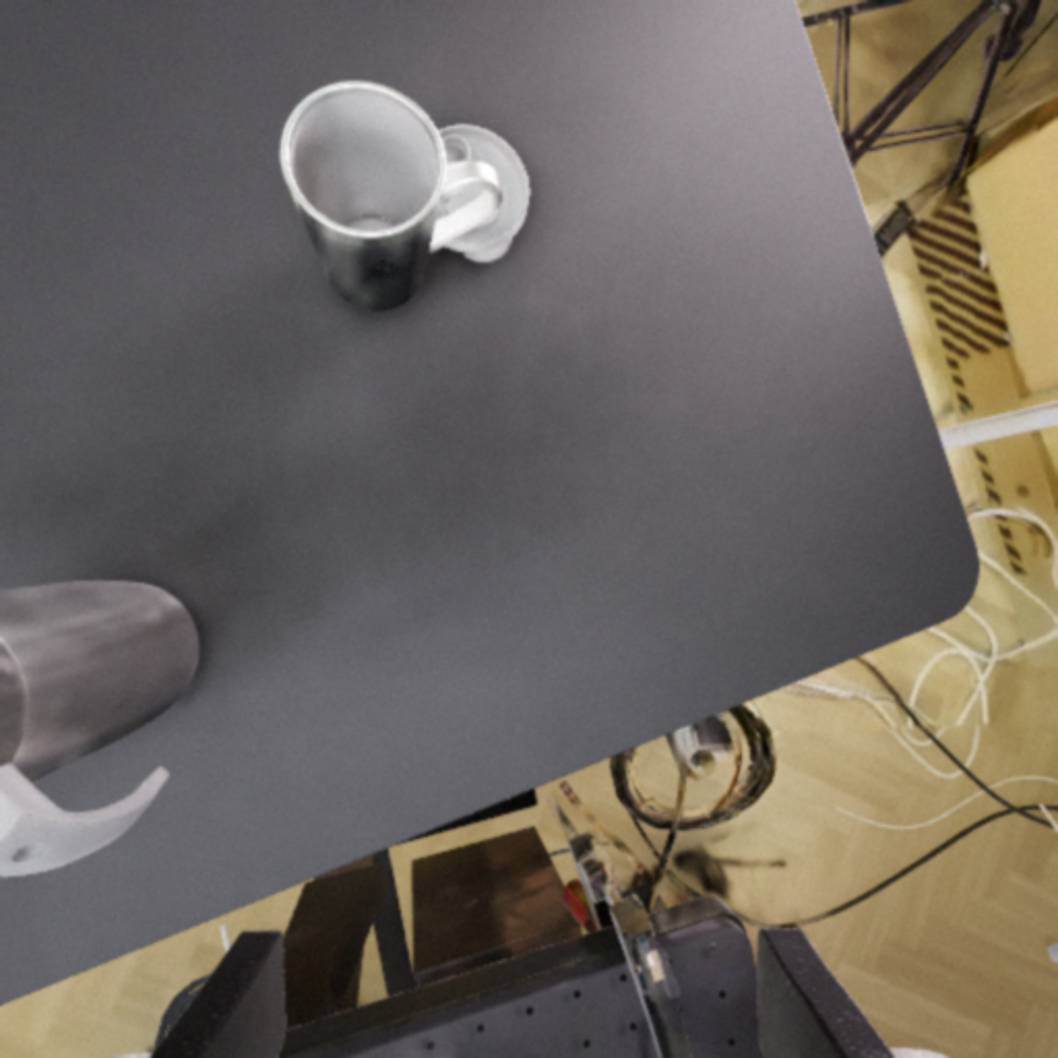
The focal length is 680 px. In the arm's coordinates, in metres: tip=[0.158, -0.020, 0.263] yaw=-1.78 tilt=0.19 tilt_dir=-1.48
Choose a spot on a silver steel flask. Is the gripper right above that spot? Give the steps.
Silver steel flask: at (96, 641)
Spot straight below the gripper: (438, 680)
Error right in the picture ≈ -0.160 m
Error up in the picture ≈ 0.043 m
Picture right, in the arm's axes = (cos(yaw), sin(yaw)) = (cos(-1.78), sin(-1.78)) = (-0.208, -0.978)
Picture up, in the arm's axes = (-sin(yaw), cos(yaw)) = (0.978, -0.208)
Move = error right × picture right + error up × picture up = -0.160 × (-0.208, -0.978) + 0.043 × (0.978, -0.208) = (0.075, 0.148) m
Target = tip + move = (0.158, -0.020) + (0.075, 0.148) = (0.233, 0.128) m
Distance to move = √(0.075² + 0.148²) = 0.166 m
Lined up (within 0.02 m)? 0.166 ≥ 0.02, so no
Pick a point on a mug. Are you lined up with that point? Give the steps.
Mug: at (381, 238)
Spot straight below the gripper: (438, 680)
Error right in the picture ≈ -0.038 m
Error up in the picture ≈ 0.248 m
Picture right, in the arm's axes = (cos(yaw), sin(yaw)) = (cos(-1.78), sin(-1.78)) = (-0.208, -0.978)
Picture up, in the arm's axes = (-sin(yaw), cos(yaw)) = (0.978, -0.208)
Move = error right × picture right + error up × picture up = -0.038 × (-0.208, -0.978) + 0.248 × (0.978, -0.208) = (0.250, -0.014) m
Target = tip + move = (0.158, -0.020) + (0.250, -0.014) = (0.408, -0.034) m
Distance to move = √(0.250² + (-0.014)²) = 0.250 m
Lined up (within 0.02 m)? 0.250 ≥ 0.02, so no
